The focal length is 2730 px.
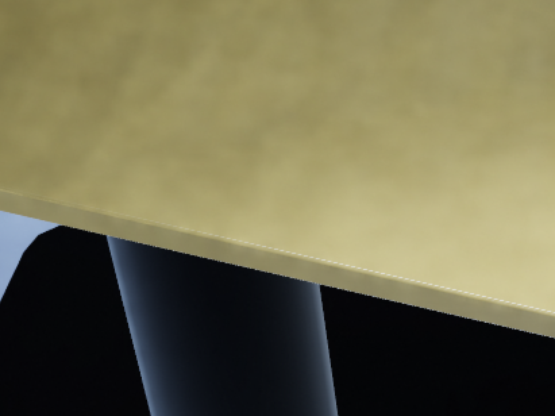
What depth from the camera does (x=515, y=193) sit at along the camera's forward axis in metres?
0.373

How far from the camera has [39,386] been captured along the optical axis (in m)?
1.234

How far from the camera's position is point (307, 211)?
0.374 meters

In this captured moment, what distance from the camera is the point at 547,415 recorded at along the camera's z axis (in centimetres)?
120.1

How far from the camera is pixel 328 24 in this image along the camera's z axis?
39.3cm

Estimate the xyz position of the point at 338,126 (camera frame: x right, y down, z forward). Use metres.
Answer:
(0.009, -0.011, 0.382)

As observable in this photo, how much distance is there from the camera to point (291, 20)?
0.394 m

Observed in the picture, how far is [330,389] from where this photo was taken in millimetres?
933

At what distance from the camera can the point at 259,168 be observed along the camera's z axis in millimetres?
379

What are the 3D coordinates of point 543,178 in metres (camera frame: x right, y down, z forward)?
(0.037, -0.004, 0.374)

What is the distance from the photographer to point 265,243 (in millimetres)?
372

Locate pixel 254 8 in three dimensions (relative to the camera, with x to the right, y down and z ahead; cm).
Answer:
(-0.3, -2.9, 39.6)
